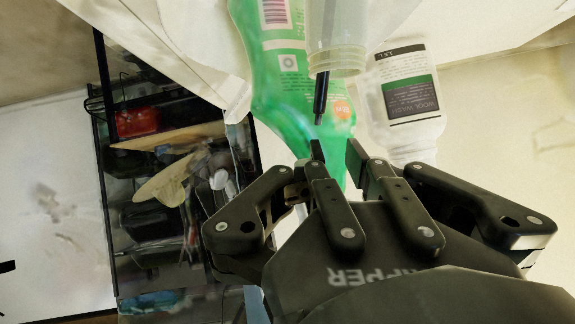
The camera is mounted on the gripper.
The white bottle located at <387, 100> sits 35.4 centimeters from the camera.
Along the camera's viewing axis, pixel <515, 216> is 8.6 centimeters out.
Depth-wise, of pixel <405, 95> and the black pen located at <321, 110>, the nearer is the black pen located at <321, 110>.
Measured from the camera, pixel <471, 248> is 7.8 centimeters away.
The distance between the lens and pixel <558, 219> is 58.5 centimeters.
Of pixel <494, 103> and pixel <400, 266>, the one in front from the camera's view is pixel <400, 266>.
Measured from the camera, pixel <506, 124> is 59.9 centimeters away.
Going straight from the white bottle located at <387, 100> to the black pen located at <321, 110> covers 22.0 centimeters.
